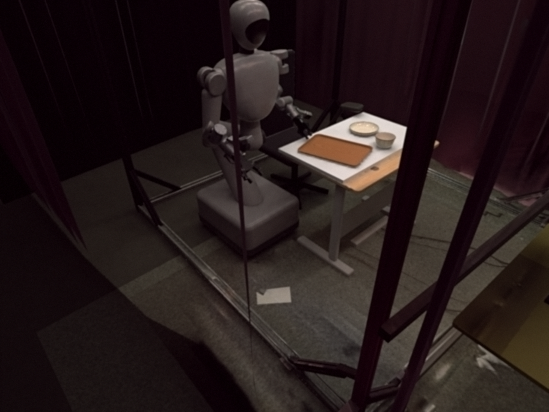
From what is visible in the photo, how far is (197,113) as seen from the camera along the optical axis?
3920 millimetres

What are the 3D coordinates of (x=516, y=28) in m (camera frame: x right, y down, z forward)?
(1.587, -1.166, 2.521)

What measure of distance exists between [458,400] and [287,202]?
1.37 meters

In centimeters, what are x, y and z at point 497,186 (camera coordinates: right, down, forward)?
(175.3, -15.7, 302.5)

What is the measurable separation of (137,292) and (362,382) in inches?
55.90

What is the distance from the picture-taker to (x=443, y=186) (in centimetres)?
309.9

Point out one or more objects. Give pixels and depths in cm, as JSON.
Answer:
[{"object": "bowl", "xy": [387, 142], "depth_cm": 219.7}, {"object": "beige plate", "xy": [366, 129], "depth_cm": 244.7}, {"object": "brown tray", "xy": [336, 149], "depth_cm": 224.7}]

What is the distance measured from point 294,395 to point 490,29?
8.996 feet

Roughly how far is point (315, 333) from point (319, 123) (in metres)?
2.23

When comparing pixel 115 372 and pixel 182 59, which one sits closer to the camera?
pixel 115 372

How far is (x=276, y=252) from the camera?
2498 millimetres

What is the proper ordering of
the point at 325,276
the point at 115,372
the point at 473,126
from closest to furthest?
the point at 115,372, the point at 325,276, the point at 473,126

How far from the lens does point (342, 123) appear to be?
8.360 ft

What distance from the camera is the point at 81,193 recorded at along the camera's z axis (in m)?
3.06

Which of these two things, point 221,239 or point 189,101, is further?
point 189,101

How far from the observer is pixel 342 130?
245.7cm

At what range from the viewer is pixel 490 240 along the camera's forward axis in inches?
57.49

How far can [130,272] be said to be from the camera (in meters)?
2.36
